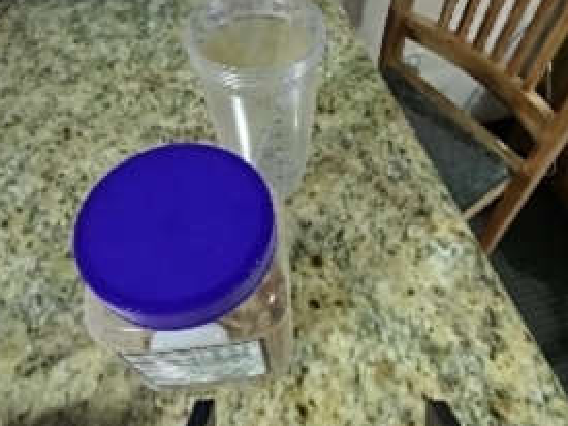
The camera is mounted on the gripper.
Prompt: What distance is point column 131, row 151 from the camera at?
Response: 51.9 centimetres

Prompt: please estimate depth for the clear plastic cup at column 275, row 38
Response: 39.6 centimetres

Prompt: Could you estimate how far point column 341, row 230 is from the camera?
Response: 45.8 centimetres

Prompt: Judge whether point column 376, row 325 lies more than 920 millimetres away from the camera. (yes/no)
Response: no

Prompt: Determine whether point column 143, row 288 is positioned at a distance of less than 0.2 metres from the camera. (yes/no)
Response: no

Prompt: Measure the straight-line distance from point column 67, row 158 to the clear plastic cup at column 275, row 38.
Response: 27.6 centimetres

